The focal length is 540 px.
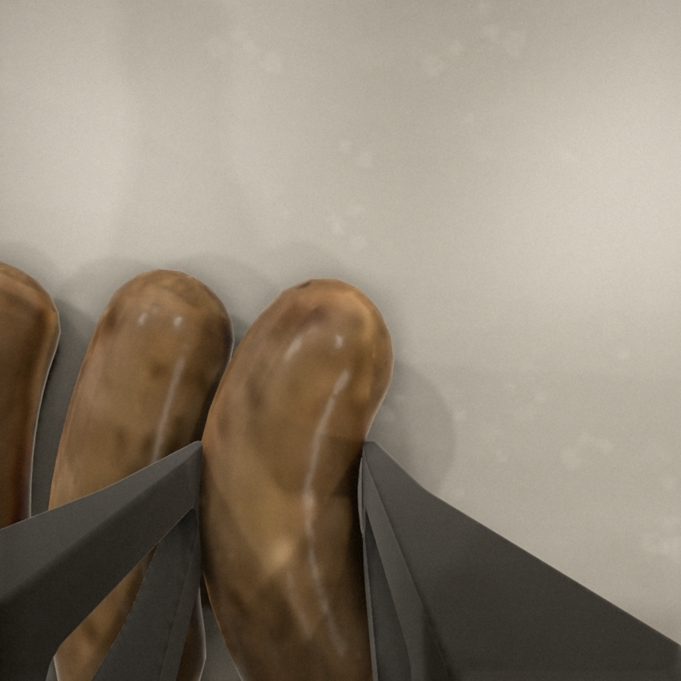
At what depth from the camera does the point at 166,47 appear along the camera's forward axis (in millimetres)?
156

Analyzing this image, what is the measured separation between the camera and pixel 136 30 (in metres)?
0.16

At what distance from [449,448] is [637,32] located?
13.0cm

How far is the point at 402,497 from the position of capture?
7.6cm

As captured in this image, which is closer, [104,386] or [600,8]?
[104,386]

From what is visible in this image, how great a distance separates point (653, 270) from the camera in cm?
14.6

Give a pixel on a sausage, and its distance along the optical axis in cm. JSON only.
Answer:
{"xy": [300, 368], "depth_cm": 9.9}

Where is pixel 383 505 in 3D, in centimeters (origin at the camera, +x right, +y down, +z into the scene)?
(0.6, 2.2, 7.3)

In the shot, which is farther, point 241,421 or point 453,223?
point 453,223

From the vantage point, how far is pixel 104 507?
0.233 ft

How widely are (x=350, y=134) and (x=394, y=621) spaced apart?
0.402 ft

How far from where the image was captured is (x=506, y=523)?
13.9 centimetres

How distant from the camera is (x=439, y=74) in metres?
0.15

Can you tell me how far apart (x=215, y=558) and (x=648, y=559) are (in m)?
0.11

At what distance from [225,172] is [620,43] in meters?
0.12

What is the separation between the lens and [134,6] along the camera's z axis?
0.517 feet

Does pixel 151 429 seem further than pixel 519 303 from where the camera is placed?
No

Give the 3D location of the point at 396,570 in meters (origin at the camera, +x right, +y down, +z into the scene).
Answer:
(0.007, 0.027, 0.062)
